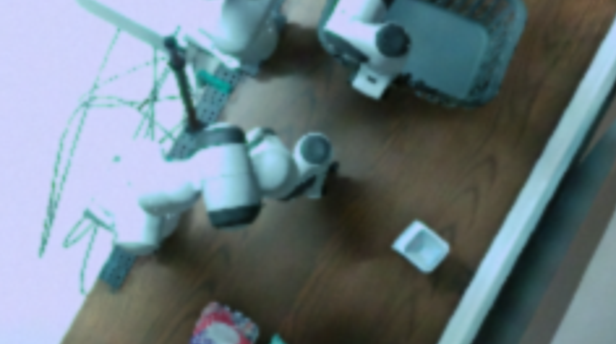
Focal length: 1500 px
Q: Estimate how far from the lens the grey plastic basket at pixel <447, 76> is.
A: About 3.74 meters from the camera.
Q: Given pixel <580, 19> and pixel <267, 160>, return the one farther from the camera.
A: Pixel <580, 19> is deeper.
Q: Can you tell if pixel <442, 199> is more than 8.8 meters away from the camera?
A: No.
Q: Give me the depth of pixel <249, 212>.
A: Around 3.03 meters.
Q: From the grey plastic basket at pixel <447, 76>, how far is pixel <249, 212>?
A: That's roughly 0.91 meters.
